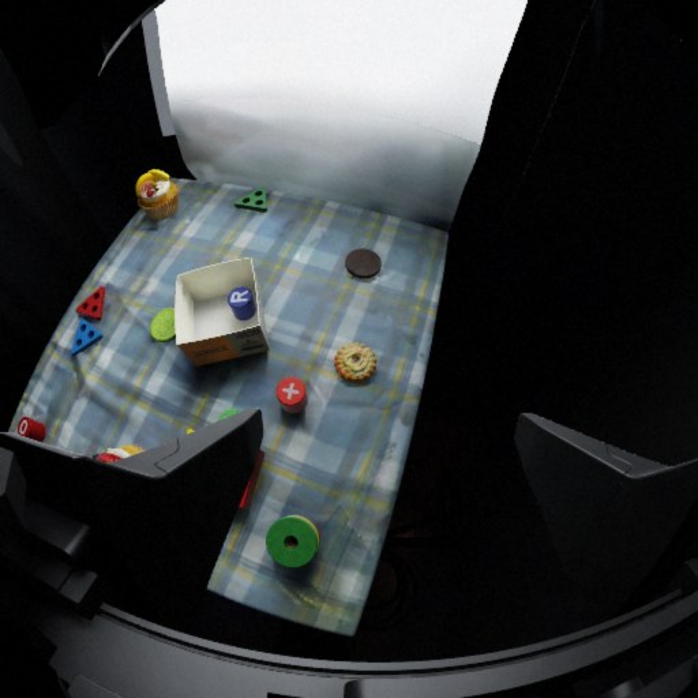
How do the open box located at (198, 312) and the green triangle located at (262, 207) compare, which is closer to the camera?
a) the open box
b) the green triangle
a

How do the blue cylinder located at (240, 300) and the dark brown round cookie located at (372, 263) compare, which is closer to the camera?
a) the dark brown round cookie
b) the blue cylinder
b

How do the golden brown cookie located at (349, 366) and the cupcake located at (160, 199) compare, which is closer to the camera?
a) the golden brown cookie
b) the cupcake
a

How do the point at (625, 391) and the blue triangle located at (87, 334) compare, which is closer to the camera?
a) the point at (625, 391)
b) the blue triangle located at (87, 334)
b

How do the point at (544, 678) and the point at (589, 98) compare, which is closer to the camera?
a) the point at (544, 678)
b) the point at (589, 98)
a

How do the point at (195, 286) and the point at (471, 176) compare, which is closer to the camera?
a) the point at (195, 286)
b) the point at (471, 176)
a

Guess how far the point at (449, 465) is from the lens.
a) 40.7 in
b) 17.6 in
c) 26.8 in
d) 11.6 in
a

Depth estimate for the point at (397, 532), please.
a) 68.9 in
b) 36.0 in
b

